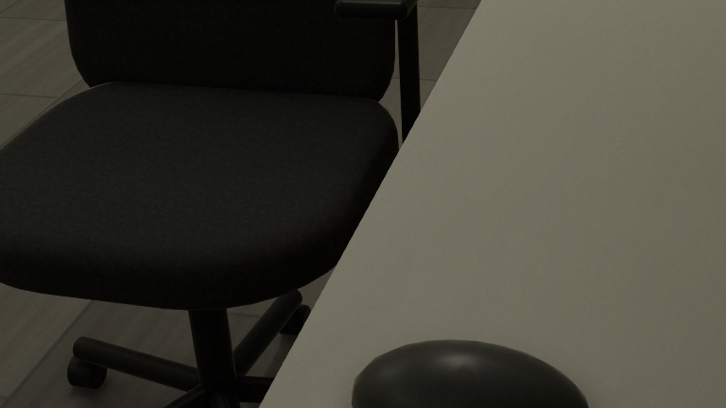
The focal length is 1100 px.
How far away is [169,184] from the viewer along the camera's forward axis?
4.052ft

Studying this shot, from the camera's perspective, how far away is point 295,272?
113.1cm

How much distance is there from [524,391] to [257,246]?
66.2 centimetres

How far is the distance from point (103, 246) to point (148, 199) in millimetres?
96

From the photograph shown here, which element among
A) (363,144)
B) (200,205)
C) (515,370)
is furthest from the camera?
(363,144)

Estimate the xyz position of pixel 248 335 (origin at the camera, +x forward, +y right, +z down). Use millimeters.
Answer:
(1595, -166, 191)

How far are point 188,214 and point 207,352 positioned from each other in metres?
0.320

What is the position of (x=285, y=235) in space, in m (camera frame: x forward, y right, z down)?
(1.128, -0.079, 0.032)

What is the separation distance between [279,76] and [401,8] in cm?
32.1

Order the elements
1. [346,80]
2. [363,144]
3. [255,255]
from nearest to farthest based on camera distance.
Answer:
[255,255]
[363,144]
[346,80]

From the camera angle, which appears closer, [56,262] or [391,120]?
[56,262]

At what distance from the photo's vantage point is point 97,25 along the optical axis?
1.482 metres

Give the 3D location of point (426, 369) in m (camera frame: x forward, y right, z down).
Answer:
(0.488, 0.028, 0.073)

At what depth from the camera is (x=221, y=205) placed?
1187mm

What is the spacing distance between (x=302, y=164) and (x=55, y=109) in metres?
0.382

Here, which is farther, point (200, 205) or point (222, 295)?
point (200, 205)

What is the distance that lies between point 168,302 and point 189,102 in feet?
1.270

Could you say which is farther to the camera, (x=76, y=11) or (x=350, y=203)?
(x=76, y=11)

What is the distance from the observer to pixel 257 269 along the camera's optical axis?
1.109m

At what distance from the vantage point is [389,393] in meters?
0.490

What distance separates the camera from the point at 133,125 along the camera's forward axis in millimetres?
1378

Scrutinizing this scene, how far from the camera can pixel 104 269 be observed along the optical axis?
1121mm

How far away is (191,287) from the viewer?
3.626 feet
